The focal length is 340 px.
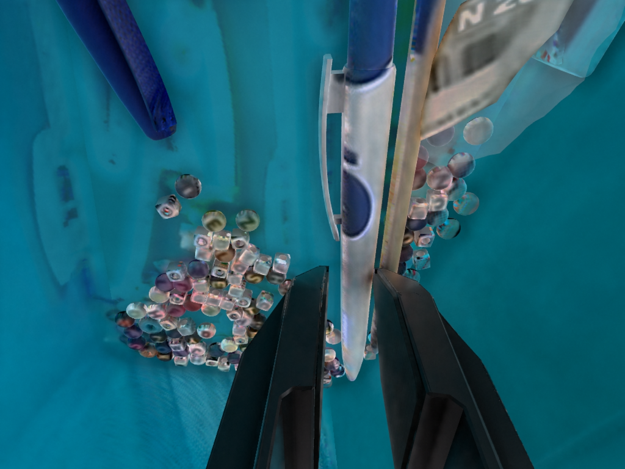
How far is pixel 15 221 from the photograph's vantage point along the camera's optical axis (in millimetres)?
80

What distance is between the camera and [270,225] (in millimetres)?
101

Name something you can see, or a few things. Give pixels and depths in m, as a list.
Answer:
- wooden stick (406, 155): 0.079 m
- round bead (245, 221): 0.096 m
- cube bead (169, 210): 0.094 m
- blue pen cap (114, 32): 0.060 m

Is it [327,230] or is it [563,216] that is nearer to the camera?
[563,216]

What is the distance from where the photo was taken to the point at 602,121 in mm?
67

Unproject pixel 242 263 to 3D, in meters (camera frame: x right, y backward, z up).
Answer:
(-0.022, -0.104, -0.009)

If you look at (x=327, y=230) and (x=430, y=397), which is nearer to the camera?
(x=430, y=397)

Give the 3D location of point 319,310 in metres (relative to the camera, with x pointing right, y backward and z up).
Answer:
(0.001, -0.068, -0.015)

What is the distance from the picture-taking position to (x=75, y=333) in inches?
4.56

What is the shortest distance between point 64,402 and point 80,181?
8.0 cm

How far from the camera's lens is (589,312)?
0.220ft

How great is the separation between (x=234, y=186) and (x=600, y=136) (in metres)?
0.083

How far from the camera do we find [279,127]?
83 millimetres

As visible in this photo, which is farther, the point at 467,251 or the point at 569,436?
the point at 467,251

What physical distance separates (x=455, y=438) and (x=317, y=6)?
82 millimetres

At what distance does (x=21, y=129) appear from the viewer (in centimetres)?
7.5

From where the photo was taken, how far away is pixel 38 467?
0.106 meters

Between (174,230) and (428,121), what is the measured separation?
0.251 ft
